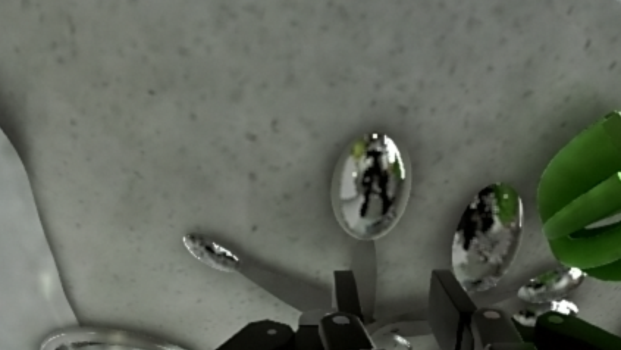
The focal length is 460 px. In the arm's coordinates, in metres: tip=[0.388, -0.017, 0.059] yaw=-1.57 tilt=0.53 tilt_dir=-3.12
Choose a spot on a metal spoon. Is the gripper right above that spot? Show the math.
Metal spoon: at (489, 240)
Where the gripper would land: (380, 235)
Error right in the image: about 0.043 m
Error up in the image: about 0.010 m
Image right, in the arm's axes = (cos(yaw), sin(yaw)) = (cos(-1.57), sin(-1.57)) = (0.001, -1.000)
Image up, in the arm's axes = (-sin(yaw), cos(yaw)) = (1.000, 0.001)
Move = error right * image right + error up * image up = 0.043 * (0.001, -1.000) + 0.010 * (1.000, 0.001) = (0.010, -0.043) m
Target = tip + move = (0.388, -0.017) + (0.010, -0.043) = (0.398, -0.060) m
Distance to move = sqrt(0.010^2 + (-0.043)^2) = 0.044 m
Lined up (within 0.02 m)? 0.044 >= 0.02, so no
